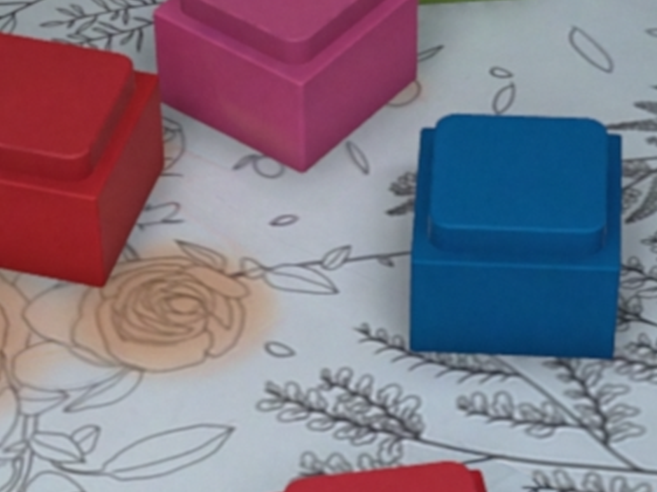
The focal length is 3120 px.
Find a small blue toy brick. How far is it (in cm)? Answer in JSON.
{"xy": [542, 196], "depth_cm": 47.1}
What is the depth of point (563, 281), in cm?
47.0
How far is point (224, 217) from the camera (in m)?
0.51
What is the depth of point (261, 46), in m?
0.50
